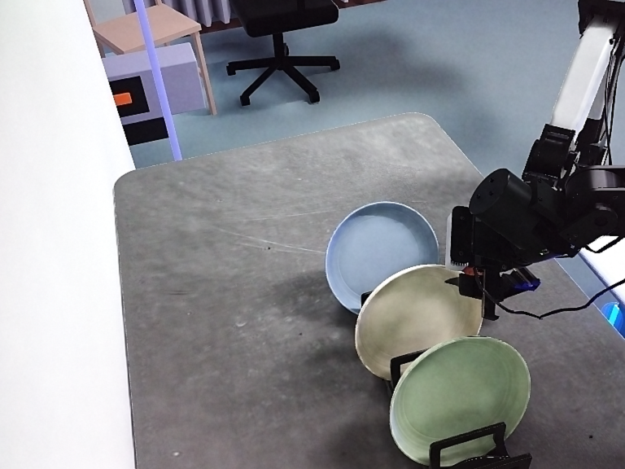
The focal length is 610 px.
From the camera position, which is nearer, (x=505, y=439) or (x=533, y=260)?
(x=533, y=260)

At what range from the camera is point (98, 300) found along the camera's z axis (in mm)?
893

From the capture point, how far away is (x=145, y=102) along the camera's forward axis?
7.089ft

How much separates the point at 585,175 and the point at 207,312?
666 millimetres

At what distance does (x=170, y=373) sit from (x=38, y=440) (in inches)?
18.68

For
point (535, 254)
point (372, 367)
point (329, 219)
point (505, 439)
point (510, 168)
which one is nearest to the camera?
point (535, 254)

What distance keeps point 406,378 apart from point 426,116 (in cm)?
87.8

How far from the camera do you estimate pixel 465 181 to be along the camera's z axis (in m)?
1.294

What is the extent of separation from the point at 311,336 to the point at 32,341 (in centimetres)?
53.0

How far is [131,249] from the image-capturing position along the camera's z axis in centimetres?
119.9

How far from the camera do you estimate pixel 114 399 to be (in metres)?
0.838

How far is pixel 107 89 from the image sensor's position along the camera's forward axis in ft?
5.941

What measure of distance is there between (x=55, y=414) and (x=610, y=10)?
3.006 feet

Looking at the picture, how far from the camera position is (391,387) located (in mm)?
901

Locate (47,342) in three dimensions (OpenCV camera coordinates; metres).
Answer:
(-0.258, 0.105, 0.594)

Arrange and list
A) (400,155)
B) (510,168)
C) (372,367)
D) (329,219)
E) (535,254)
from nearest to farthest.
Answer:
(535,254), (372,367), (329,219), (400,155), (510,168)

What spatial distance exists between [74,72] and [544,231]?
3.170 feet

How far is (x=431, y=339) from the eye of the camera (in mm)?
924

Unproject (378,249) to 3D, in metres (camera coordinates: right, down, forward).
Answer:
(0.111, 0.025, 1.018)

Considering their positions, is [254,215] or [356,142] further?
[356,142]

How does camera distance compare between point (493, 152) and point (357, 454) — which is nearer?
point (357, 454)

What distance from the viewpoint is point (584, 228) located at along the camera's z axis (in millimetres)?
627

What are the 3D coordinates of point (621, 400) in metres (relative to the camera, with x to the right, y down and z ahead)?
(0.451, 0.242, 0.891)
